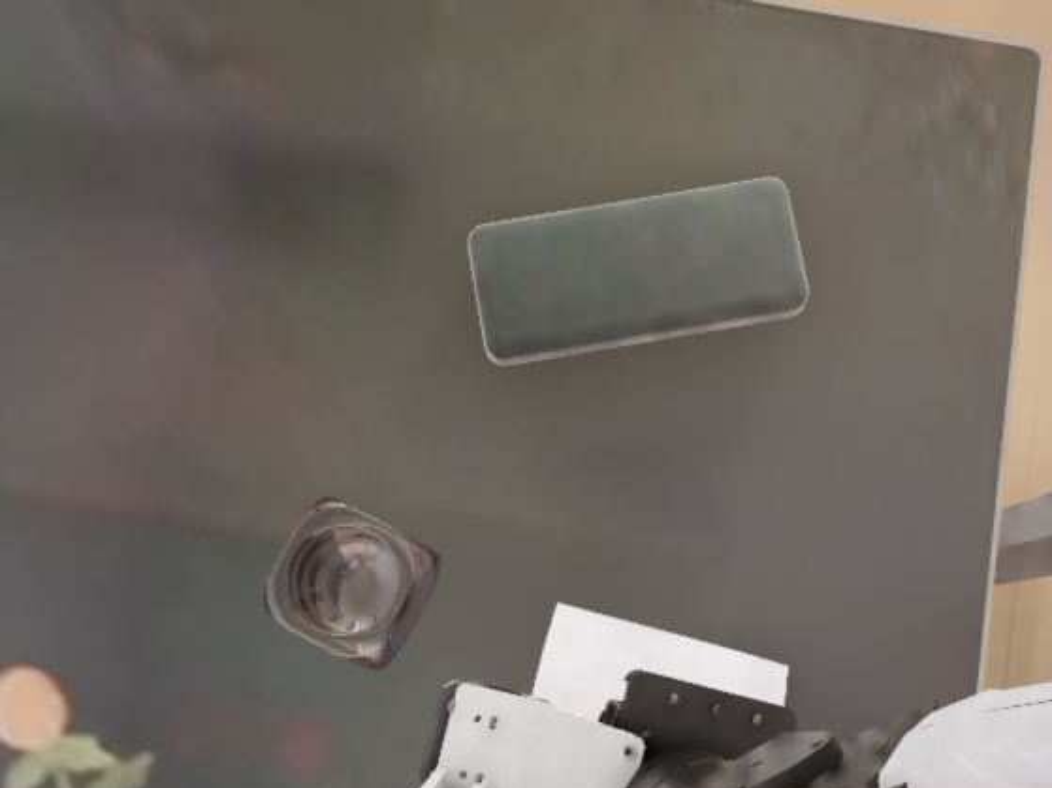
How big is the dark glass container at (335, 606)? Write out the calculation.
Actual size ≈ 6.8 cm
Edges: (283, 549), (417, 619)
Apparent size = √((417 − 283)² + (619 − 549)²) = 151 px
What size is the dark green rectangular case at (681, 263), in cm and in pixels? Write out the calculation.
Actual size ≈ 15.4 cm
Edges: (476, 298), (799, 244)
Apparent size = √((799 − 476)² + (298 − 244)²) = 327 px
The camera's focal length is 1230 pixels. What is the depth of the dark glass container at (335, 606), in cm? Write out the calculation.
Depth = focal length × actual size / apparent size = 1230 × 6.8 / 151 = 55.4 cm
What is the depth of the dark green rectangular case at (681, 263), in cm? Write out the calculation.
Depth = focal length × actual size / apparent size = 1230 × 15.4 / 327 = 57.9 cm
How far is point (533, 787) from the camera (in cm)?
42.5
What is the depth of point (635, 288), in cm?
57.5
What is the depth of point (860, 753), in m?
0.287
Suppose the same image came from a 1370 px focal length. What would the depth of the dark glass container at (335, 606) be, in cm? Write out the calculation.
Depth = focal length × actual size / apparent size = 1370 × 6.8 / 151 = 61.7 cm
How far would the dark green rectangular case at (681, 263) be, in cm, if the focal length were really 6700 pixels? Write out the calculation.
Depth = focal length × actual size / apparent size = 6700 × 15.4 / 327 = 315.5 cm
